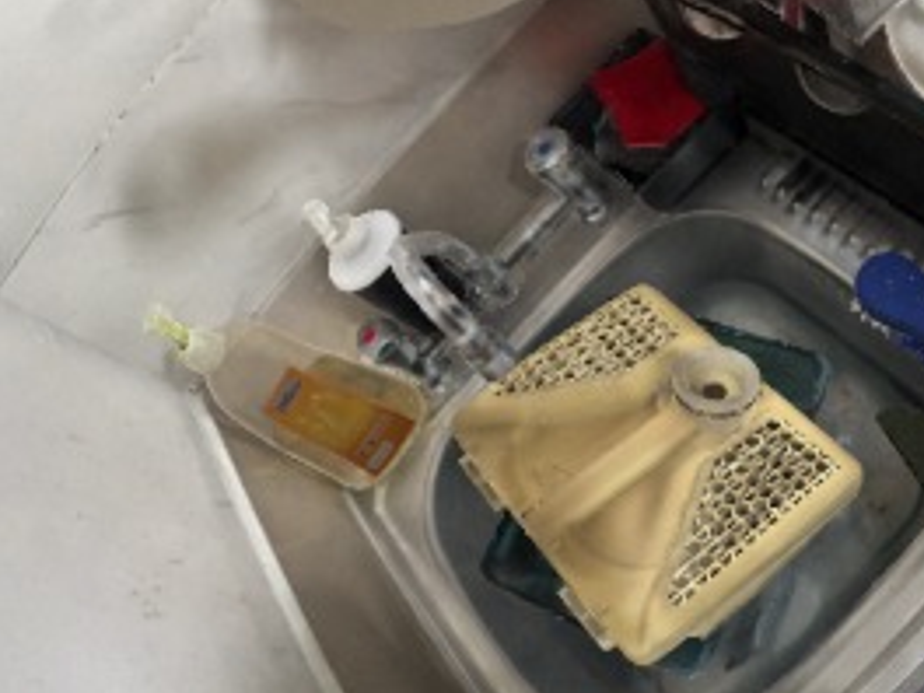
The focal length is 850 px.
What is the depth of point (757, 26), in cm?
53.2
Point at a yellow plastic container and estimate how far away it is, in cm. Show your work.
Position in the image: (586, 495)
Opposite edges: (542, 555), (759, 381)
Size in pixels = sqrt((759 - 542)**2 + (555 - 381)**2) = 278 px
Physical size ~ 19.0 cm
Distance = focal length * physical size / size in pixels = 850 * 19.0 / 278 = 58.1 cm
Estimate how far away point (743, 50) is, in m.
0.620
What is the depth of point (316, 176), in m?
0.643
